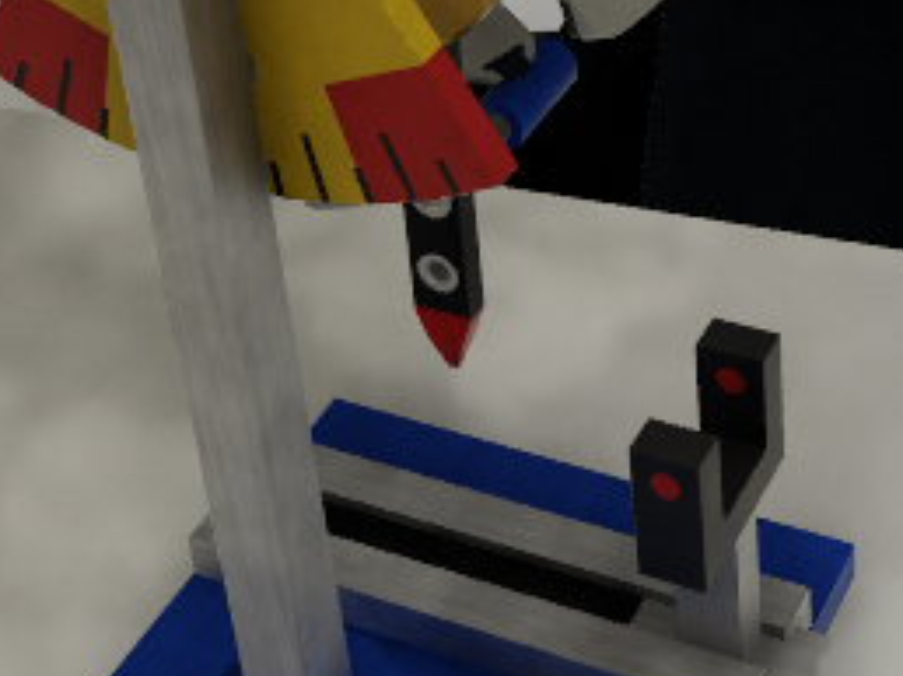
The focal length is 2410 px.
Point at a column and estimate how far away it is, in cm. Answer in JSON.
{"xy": [229, 352], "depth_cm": 38.4}
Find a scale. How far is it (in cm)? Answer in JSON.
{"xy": [393, 117], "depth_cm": 36.1}
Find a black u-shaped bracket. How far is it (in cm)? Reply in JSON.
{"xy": [708, 565], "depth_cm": 44.8}
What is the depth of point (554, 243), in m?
0.632
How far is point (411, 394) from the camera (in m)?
0.586
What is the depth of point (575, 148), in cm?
133.0
